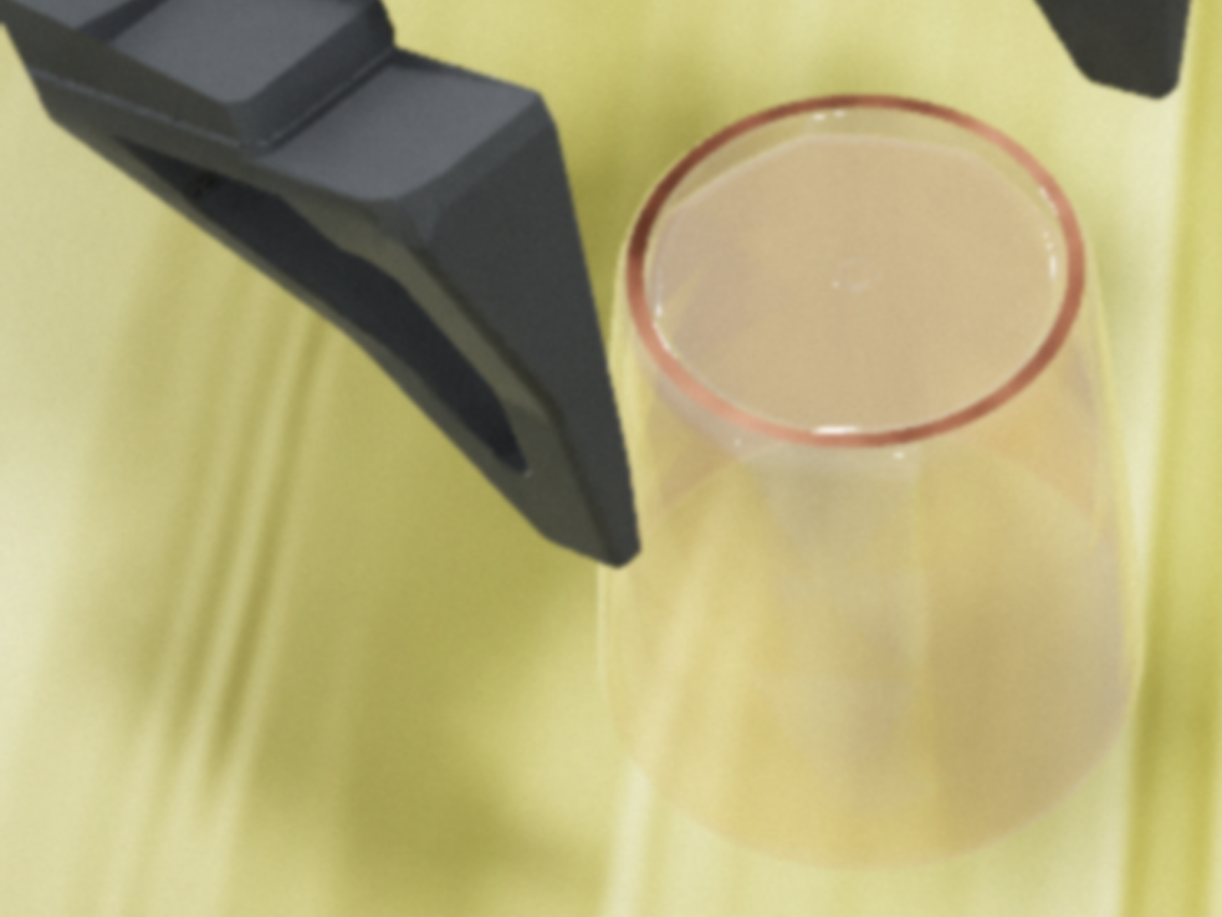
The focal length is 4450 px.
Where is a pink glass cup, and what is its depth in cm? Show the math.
Location: (898, 678)
Edge pixels: (870, 96), (870, 870)
Size in pixels = 870 − 96 = 774 px
Physical size ≈ 9.8 cm
Distance = focal length × physical size / size in pixels = 4450 × 9.8 / 774 = 56.3 cm
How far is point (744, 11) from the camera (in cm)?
65.6
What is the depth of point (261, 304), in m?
0.62
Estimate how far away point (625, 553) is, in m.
0.49
